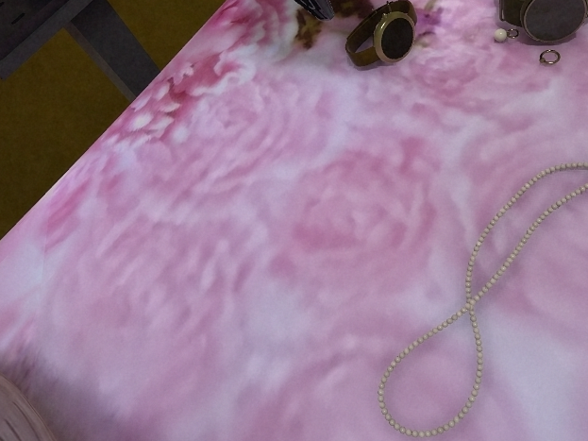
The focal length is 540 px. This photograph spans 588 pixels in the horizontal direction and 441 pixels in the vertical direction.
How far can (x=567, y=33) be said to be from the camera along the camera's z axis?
1.053ft

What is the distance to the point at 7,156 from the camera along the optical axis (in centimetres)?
135.8

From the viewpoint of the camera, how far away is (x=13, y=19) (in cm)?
48.9

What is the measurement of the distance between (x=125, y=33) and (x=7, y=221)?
32.44 inches

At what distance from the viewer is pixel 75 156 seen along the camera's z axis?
1273mm

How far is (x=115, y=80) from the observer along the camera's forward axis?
0.616 m

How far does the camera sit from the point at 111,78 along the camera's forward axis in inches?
24.43

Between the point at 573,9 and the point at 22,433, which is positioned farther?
the point at 573,9

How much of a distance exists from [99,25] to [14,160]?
926 mm

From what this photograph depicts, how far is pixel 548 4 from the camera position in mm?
309

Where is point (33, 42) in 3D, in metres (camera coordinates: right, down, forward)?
(-0.232, -0.161, 0.488)

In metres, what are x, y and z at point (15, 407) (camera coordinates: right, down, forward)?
(-0.135, 0.090, 0.285)

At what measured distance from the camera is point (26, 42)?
0.484 metres

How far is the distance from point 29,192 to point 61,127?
7.39 inches

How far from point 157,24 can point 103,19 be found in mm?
978
